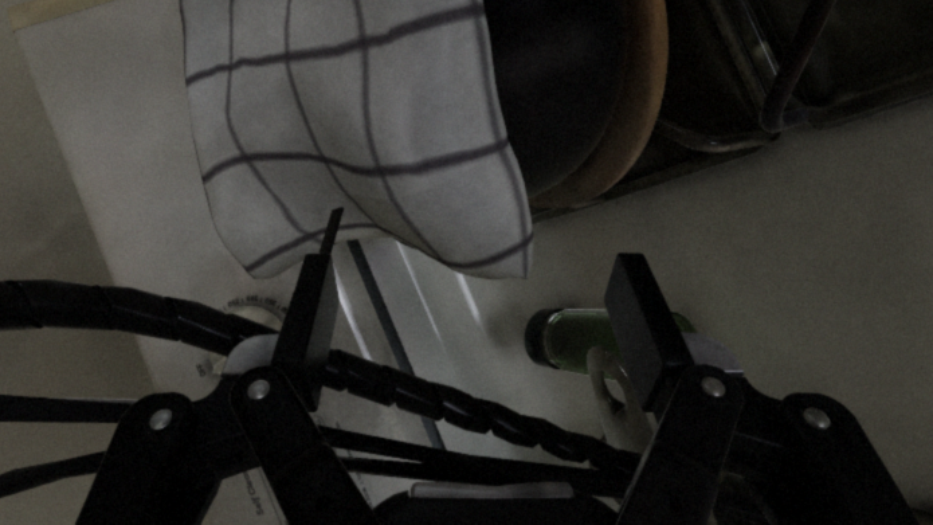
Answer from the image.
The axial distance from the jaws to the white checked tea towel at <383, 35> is 24 millimetres.
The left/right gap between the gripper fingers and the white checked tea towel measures 26 millimetres left.
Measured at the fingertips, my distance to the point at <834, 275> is 175 millimetres.
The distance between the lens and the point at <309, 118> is 172 millimetres.
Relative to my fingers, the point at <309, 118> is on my left.
